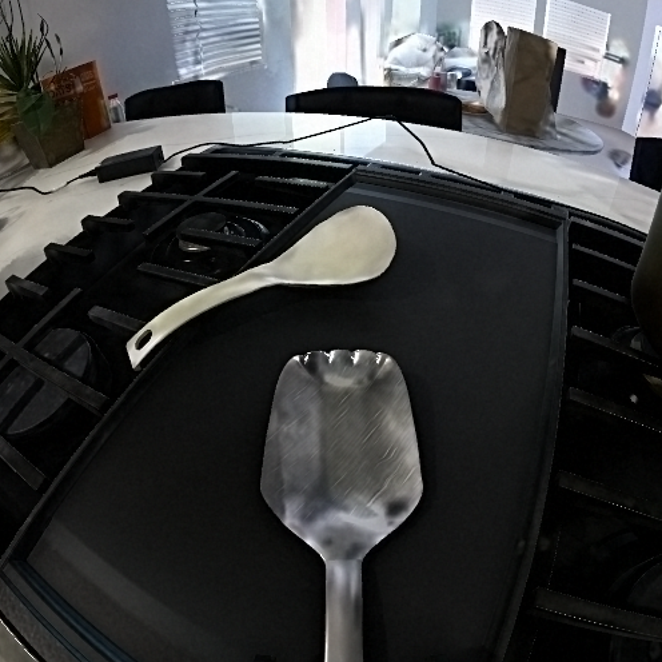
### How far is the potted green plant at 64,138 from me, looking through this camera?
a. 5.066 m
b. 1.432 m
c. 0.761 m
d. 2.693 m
c

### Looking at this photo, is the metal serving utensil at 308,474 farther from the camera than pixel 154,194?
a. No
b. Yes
a

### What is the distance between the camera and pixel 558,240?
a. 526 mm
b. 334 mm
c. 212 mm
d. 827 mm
b

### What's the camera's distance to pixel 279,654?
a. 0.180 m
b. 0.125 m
b

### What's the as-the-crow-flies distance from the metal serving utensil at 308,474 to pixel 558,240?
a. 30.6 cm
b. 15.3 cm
a

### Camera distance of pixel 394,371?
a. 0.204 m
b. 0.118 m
a

